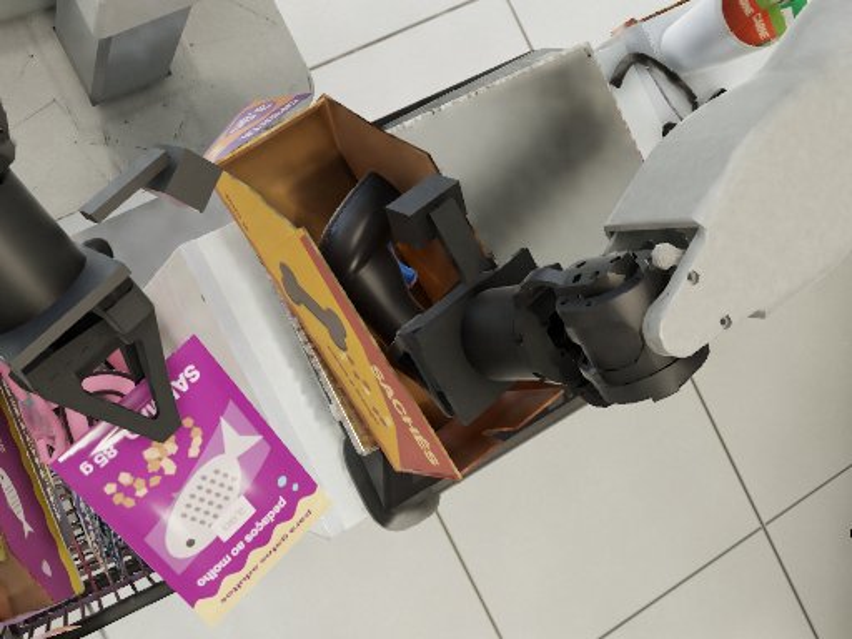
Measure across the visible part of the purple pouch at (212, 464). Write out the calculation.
Real span ≈ 9.6 cm
Endpoints: (130, 547), (261, 416)
Span in the image = √((261 − 130)² + (547 − 416)²) = 185 px
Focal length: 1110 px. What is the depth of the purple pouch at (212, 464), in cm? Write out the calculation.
Depth = focal length × real span / span in the image = 1110 × 9.6 / 185 = 57.6 cm
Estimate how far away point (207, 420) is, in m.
0.580
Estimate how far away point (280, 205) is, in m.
0.858
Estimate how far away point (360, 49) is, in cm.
195.5
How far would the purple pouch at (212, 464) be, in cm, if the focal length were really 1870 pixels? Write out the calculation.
Depth = focal length × real span / span in the image = 1870 × 9.6 / 185 = 97.0 cm
